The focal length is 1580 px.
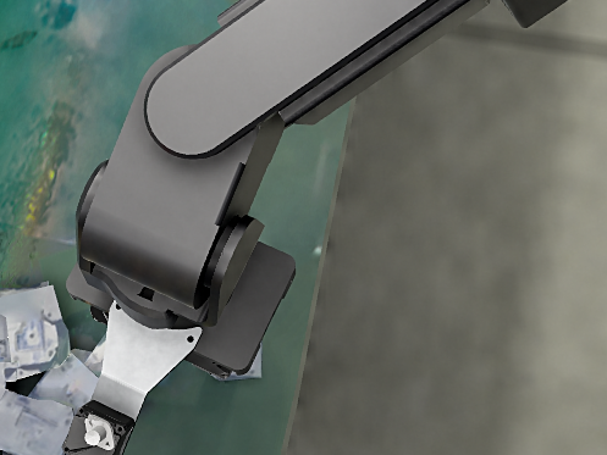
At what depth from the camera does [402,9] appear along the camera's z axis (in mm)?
655

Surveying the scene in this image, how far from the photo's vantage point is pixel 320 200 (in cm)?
95.1

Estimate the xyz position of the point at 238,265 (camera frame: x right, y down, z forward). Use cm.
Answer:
(-3.0, 1.7, 72.0)

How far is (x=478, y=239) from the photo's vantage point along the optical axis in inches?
67.26

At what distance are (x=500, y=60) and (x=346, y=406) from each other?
428 millimetres

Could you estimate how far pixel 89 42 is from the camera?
99.3 cm

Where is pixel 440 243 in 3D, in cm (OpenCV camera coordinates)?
(14.6, 1.7, 170.9)

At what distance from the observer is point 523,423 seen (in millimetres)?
1644

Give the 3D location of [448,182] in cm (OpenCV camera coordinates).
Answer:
(15.7, -4.9, 173.0)

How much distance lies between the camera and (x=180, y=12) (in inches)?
39.23

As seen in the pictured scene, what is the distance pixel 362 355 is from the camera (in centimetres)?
167.5

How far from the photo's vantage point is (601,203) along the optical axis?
171.4cm

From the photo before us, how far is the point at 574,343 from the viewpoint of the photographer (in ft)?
5.472

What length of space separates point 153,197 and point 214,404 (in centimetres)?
25.6
